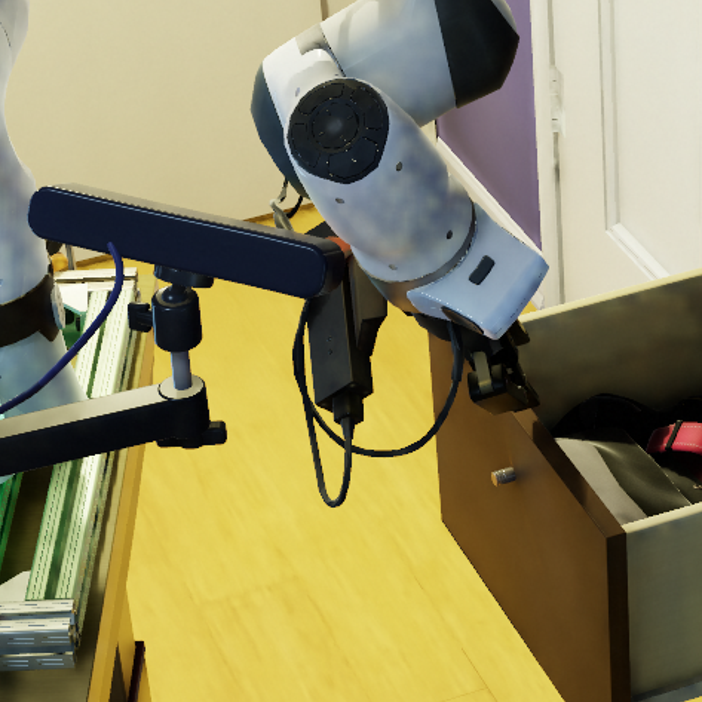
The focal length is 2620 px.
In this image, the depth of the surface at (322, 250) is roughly 136 centimeters.
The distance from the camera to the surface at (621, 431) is 215 centimeters.
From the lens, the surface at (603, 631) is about 190 centimeters away.
